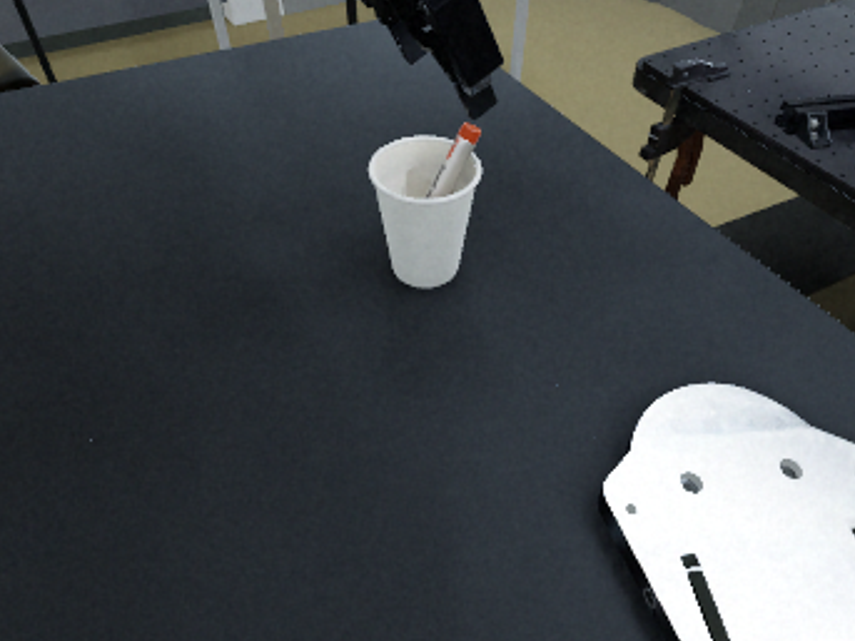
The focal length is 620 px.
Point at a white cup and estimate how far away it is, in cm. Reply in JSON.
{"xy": [437, 233], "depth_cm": 48.9}
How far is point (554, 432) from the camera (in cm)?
44.5
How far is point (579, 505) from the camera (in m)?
0.407
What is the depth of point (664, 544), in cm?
37.0
